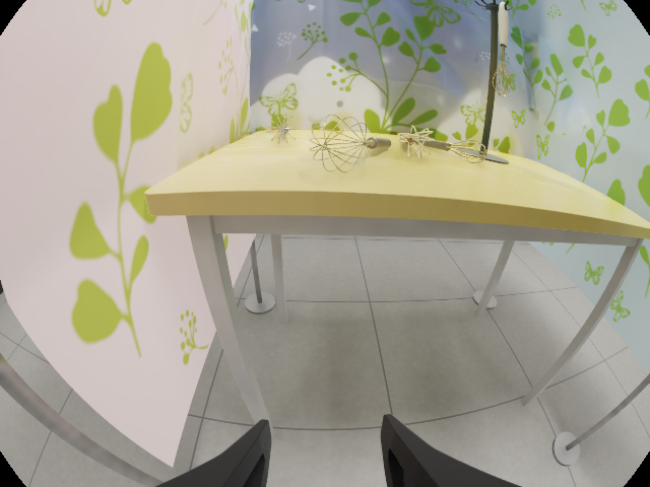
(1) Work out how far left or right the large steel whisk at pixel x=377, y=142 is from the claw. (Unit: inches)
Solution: Probably 3.2 inches to the right.
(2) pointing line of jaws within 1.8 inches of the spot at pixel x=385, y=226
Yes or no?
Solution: No.
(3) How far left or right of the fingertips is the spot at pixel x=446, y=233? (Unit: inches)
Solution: 5.8 inches to the right, roughly.
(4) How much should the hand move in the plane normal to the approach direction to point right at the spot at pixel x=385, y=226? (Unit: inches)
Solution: The in-plane displacement from the gripper axis to the spot at pixel x=385, y=226 amounts to 2.7 inches to the right and 2.7 inches up.
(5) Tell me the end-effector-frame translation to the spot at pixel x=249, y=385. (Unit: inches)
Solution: You'd move 5.8 inches to the left, 9.5 inches down and 13.1 inches forward.
